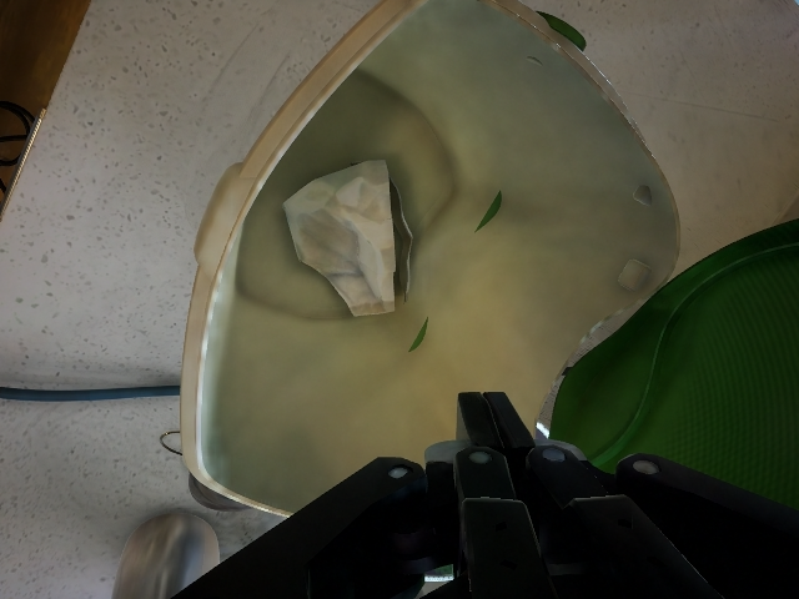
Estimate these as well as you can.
The white paper towel is roughly 9 cm across.
As the crow flies, the power cord at (54, 397) to the white paper towel at (335, 212) is 25 cm.
